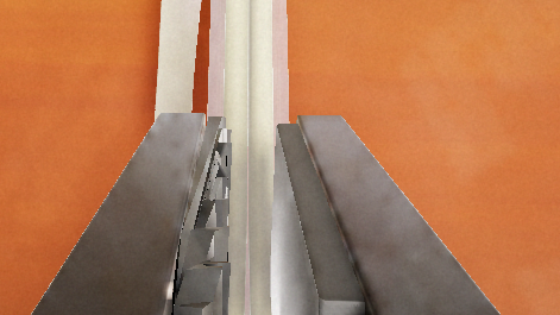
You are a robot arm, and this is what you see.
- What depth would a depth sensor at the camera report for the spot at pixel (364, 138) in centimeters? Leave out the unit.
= 13.0
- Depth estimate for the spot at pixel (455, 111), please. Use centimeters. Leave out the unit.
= 13.4
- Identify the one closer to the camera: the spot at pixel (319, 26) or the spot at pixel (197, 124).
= spot at pixel (197, 124)
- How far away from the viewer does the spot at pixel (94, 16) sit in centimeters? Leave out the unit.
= 13.7
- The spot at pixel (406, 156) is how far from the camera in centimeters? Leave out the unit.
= 12.9
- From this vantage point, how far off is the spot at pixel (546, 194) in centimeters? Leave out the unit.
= 12.8
